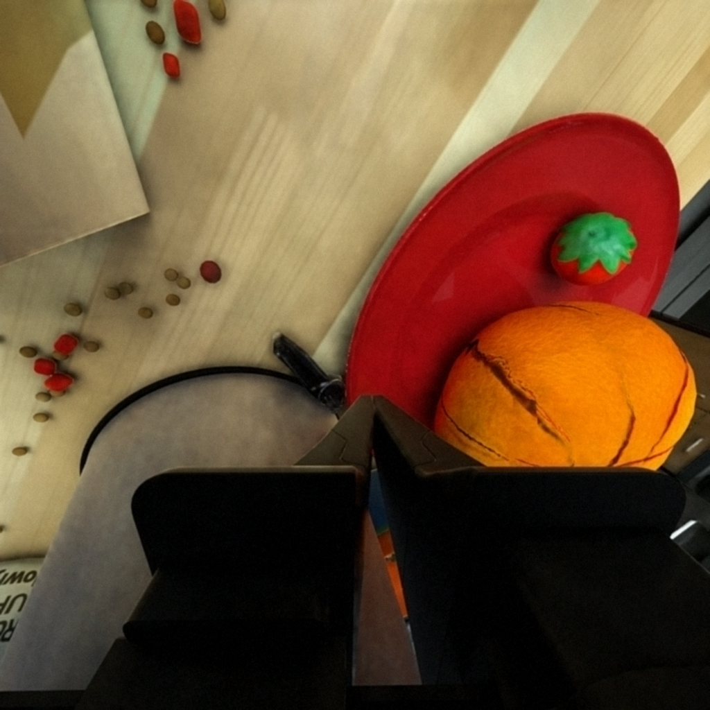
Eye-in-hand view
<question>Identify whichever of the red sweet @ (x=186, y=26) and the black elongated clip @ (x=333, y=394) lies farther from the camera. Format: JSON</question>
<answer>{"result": "black elongated clip"}</answer>
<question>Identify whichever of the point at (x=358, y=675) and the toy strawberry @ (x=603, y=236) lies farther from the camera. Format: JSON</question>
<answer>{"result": "toy strawberry @ (x=603, y=236)"}</answer>
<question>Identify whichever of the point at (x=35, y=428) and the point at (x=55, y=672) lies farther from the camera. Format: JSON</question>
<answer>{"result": "point at (x=35, y=428)"}</answer>
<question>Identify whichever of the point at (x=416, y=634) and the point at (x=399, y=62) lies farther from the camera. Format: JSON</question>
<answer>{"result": "point at (x=399, y=62)"}</answer>
